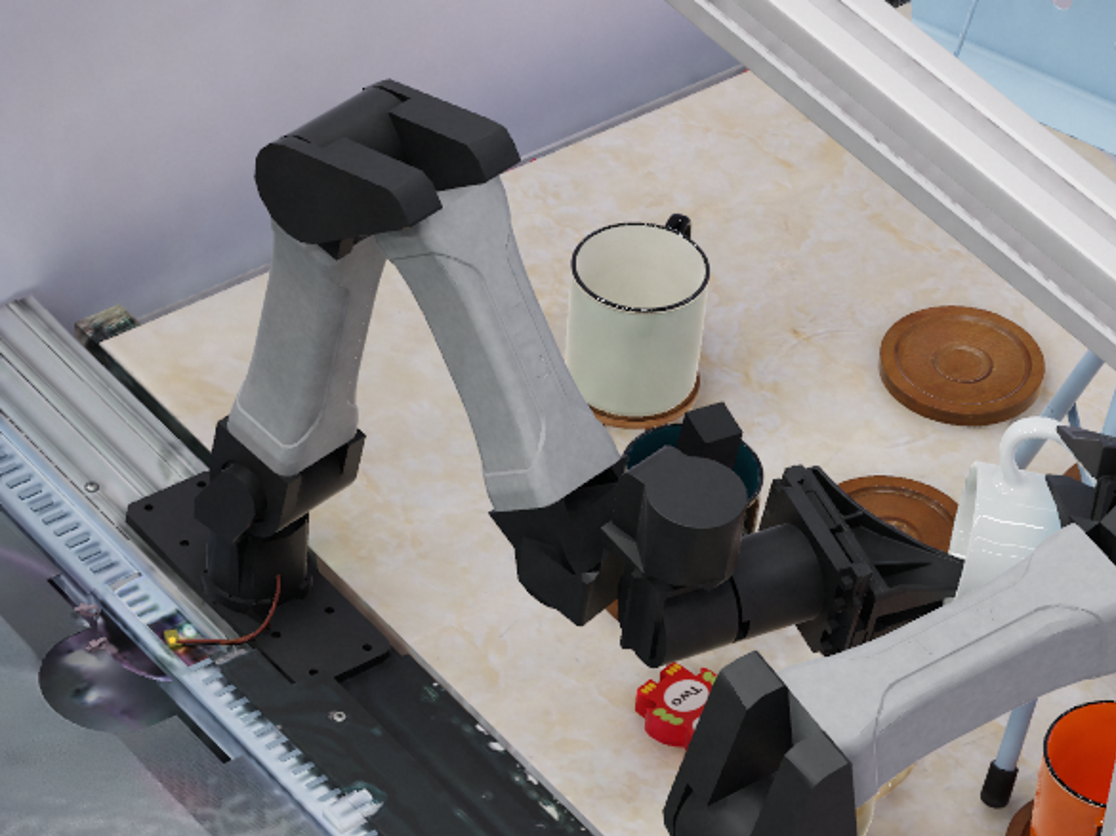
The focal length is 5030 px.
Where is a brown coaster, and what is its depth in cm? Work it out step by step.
Position in the image: (981, 386)
Edge pixels: (877, 365), (1044, 365)
Apparent span = 1044 - 877 = 167 px
Physical span ≈ 11.2 cm
Depth = focal length · physical span / apparent span = 5030 · 11.2 / 167 = 337.3 cm
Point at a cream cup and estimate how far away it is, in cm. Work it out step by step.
Position in the image: (622, 275)
Edge pixels: (630, 415), (643, 223)
Apparent span = √((643 - 630)² + (415 - 223)²) = 192 px
Physical span ≈ 12.6 cm
Depth = focal length · physical span / apparent span = 5030 · 12.6 / 192 = 330.1 cm
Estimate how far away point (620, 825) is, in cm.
300.9
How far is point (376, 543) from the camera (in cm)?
317.4
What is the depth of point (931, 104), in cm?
191.8
